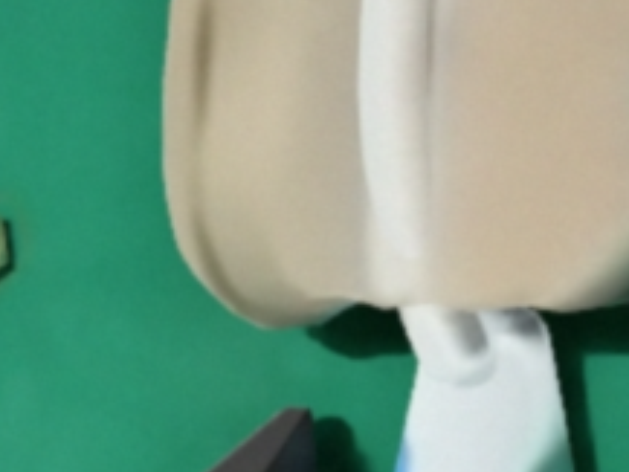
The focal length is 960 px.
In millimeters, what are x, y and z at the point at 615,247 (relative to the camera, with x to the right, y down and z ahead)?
(28, 1, 89)

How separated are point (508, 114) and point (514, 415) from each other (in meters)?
0.03

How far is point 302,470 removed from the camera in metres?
0.11

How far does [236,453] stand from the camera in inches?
4.03

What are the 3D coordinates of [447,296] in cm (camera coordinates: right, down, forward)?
(1.2, 0.6, 9.2)

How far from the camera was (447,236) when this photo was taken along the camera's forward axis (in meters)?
0.09

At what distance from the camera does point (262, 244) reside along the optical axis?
3.82 inches

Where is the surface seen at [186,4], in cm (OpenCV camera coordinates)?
(-1.3, -2.4, 10.1)

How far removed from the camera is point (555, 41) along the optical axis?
0.281ft

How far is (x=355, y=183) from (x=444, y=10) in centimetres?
1.8

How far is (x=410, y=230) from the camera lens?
90 mm

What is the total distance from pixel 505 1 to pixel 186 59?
3.3 cm

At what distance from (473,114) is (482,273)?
1.5cm

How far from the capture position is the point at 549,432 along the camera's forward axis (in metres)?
0.10

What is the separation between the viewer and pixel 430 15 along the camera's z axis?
88 mm

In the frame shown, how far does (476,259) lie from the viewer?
90 millimetres
